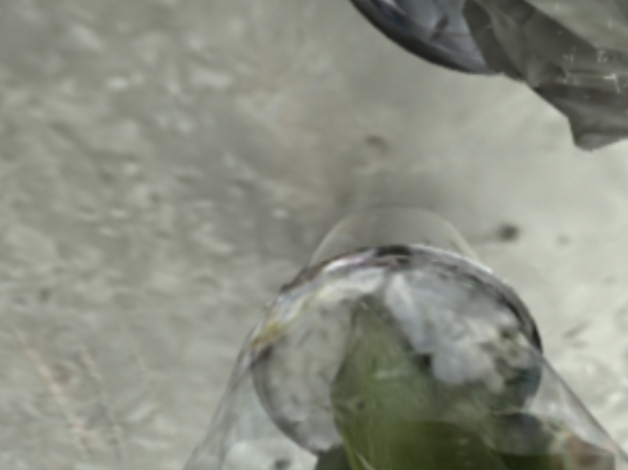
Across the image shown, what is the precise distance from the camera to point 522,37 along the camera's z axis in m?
0.09

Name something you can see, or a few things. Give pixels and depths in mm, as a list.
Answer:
- grafted cactus [414,396]: 132 mm

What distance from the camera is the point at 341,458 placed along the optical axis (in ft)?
0.64

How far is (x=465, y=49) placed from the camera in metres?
0.19

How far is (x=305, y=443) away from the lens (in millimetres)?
221

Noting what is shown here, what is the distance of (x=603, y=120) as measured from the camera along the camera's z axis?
108 millimetres
